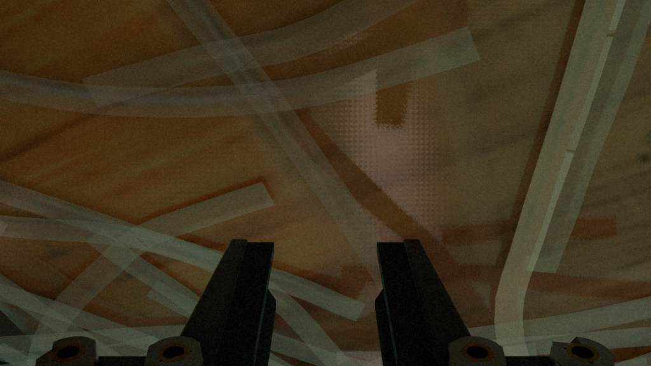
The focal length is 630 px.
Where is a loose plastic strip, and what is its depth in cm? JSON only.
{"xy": [594, 27], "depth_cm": 18.4}
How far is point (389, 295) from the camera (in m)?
0.15
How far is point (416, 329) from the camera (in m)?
0.14
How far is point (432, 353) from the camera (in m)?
0.13
